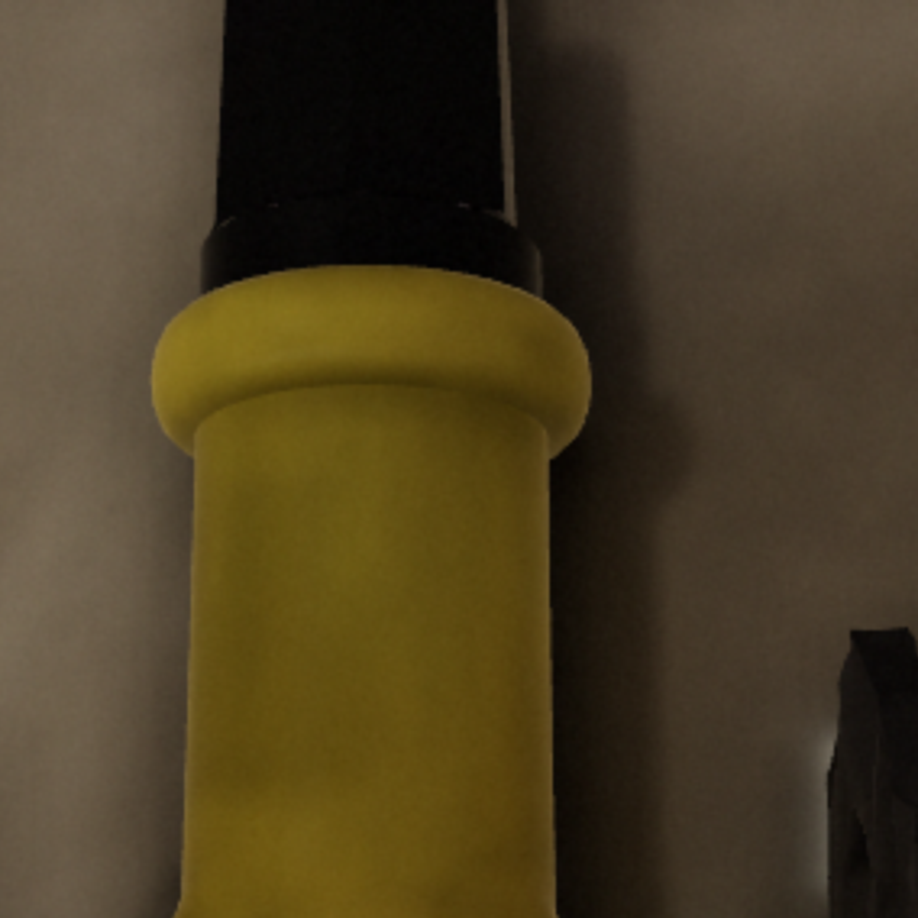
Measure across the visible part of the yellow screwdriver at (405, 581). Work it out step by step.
True span ~ 1.4 cm
Opposite edges: (191, 581), (548, 581)
Span in the image = 548 - 191 = 357 px
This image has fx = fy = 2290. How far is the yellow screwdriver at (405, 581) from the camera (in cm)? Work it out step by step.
Depth = focal length * true span / span in the image = 2290 * 1.4 / 357 = 9.0 cm
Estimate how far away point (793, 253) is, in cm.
10.2
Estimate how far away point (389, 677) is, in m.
0.088
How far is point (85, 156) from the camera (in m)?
0.118
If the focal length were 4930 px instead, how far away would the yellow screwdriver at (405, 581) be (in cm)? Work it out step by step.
Depth = focal length * true span / span in the image = 4930 * 1.4 / 357 = 19.3 cm
